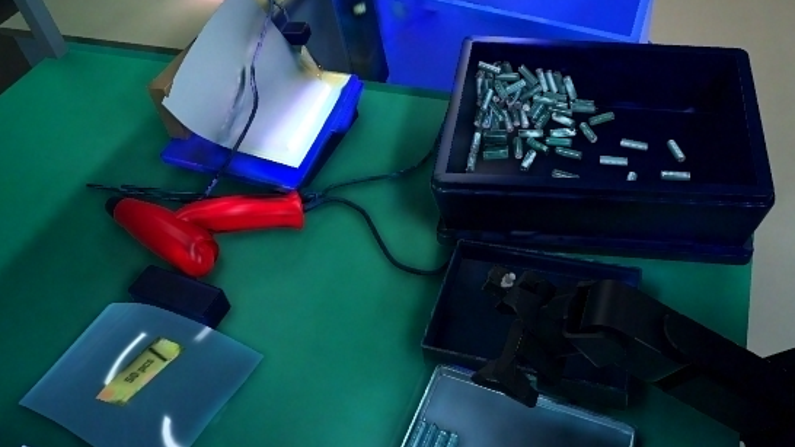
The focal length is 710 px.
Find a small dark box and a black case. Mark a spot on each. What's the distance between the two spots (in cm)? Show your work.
Small dark box: at (171, 296), depth ≈ 101.9 cm
Black case: at (720, 99), depth ≈ 115.1 cm
Difference in the image plane ≈ 89.6 cm
Depth difference = 115.1 − 101.9 = 13.2 cm
Straight-line distance = √(difference in the image plane² + depth difference²) = √(89.6² + 13.2²) = 90.6 cm
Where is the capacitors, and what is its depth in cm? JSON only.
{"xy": [551, 102], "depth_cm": 121.4}
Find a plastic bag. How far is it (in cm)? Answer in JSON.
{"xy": [163, 377], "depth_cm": 92.0}
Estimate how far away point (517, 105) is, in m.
1.211
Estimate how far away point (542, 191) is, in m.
0.957
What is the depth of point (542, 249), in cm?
102.7
